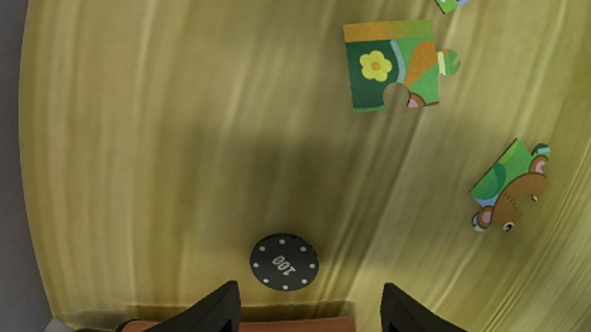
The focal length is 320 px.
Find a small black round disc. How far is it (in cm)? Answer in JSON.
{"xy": [277, 268], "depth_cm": 17.7}
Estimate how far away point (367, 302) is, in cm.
19.4
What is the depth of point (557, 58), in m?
0.131
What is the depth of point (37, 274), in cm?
18.4
